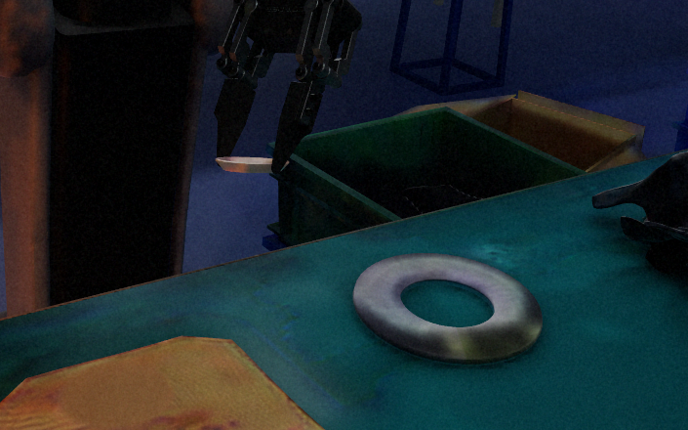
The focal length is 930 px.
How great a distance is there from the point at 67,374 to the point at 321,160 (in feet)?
3.603

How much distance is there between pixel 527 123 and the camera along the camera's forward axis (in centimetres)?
239.9

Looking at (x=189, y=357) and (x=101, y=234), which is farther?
(x=101, y=234)

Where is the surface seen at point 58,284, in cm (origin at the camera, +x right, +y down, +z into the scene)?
(-35.3, 8.6, 114.2)

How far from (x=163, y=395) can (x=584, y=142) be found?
1.935 m

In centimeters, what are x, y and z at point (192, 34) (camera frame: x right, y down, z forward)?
(-16.8, -20.0, 103.9)

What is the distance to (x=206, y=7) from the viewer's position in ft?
3.388

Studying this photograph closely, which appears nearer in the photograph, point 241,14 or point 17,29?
point 241,14

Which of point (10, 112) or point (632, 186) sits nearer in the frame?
point (632, 186)

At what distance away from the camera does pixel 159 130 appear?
109.1 centimetres

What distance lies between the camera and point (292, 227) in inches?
61.35

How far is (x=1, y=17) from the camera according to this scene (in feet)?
2.996

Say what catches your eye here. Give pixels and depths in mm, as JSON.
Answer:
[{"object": "small white dish", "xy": [253, 166], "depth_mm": 597}, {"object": "flat ring", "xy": [505, 302], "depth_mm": 660}]

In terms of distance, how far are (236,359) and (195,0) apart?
1.871 ft

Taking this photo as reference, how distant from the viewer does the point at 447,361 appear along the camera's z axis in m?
0.595

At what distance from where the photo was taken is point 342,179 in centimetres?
167.0

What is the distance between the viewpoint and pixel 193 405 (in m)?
0.532

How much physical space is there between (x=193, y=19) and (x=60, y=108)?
0.582 ft
